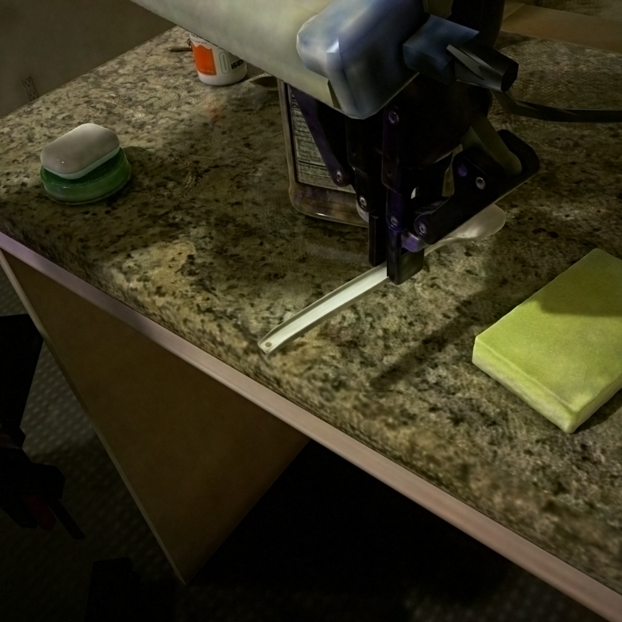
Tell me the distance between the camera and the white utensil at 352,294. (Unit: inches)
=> 13.1
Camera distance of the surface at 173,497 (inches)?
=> 43.2
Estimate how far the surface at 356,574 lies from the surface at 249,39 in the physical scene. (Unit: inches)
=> 49.0
